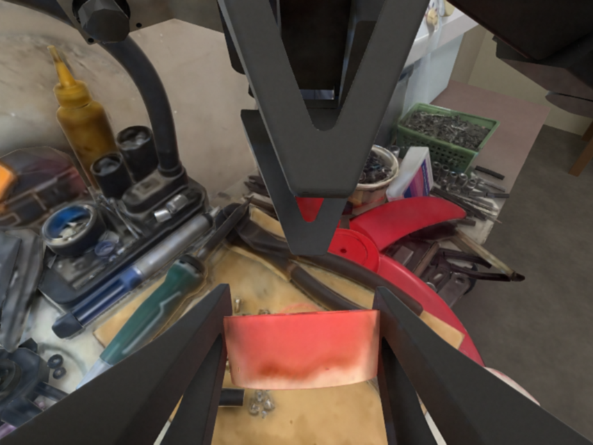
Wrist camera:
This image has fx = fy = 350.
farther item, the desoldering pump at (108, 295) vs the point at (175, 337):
The desoldering pump at (108, 295).
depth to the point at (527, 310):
107.9 cm.
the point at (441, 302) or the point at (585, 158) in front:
The point at (441, 302).
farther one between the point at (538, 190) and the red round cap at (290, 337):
The point at (538, 190).
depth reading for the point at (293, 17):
14.8 cm.
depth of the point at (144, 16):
15.0 cm.
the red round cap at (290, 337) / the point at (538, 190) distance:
172.3 cm.
